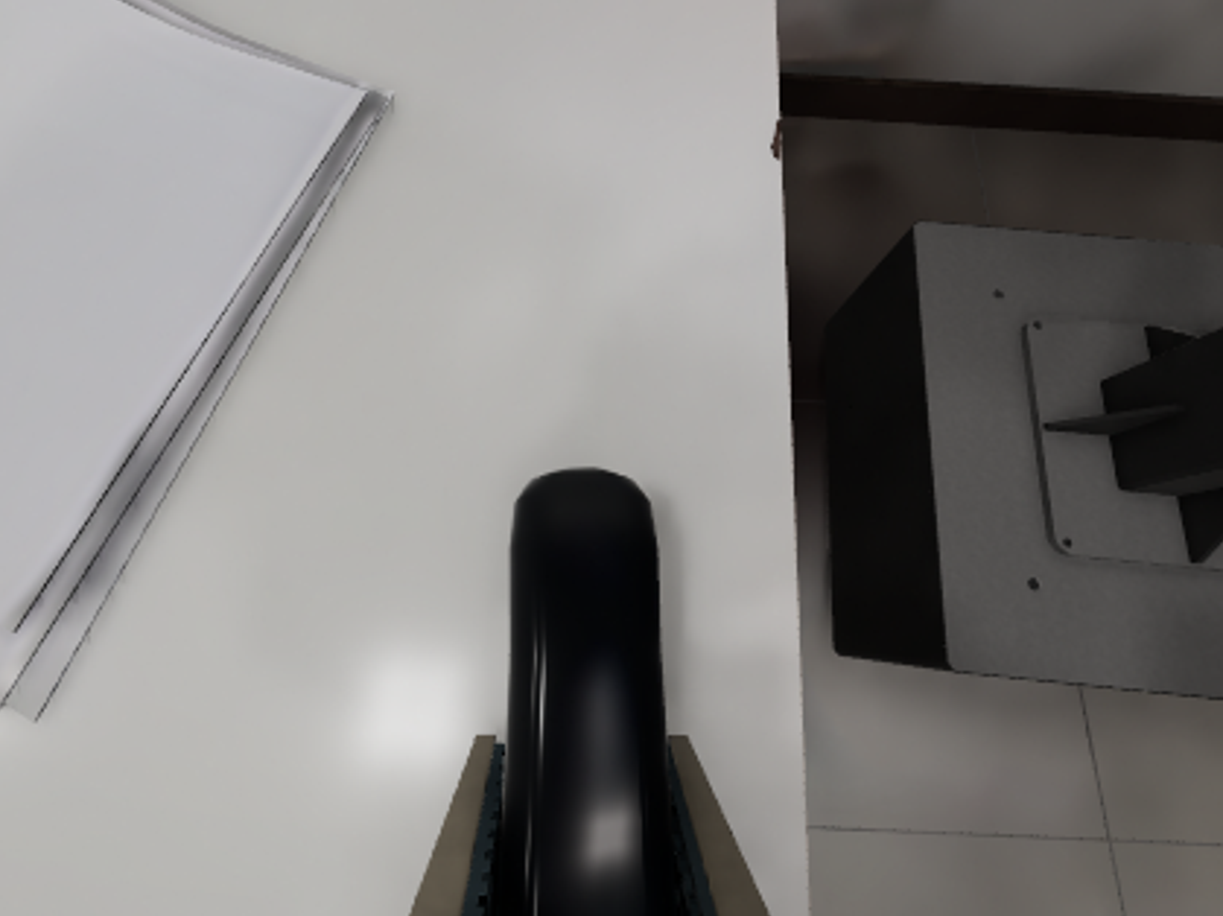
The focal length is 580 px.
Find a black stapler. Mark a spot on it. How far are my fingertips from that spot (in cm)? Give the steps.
Where the fingertips would meet: pixel (581, 785), depth ~ 12.4 cm
Black stapler: pixel (608, 745), depth ~ 9.6 cm
Forward = object depth - fingertip depth = 9.6 - 12.4 = -2.8 cm
Right of the fingertips ~ 0.4 cm
Down from the fingertips ~ -2.2 cm
Distance = sqrt(forward**2 + right**2 + down**2) = sqrt((-2.8)**2 + 0.4**2 + (-2.2)**2) = 3.6 cm
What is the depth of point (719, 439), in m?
0.185
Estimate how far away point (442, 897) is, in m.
0.086
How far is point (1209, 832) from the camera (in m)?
0.765
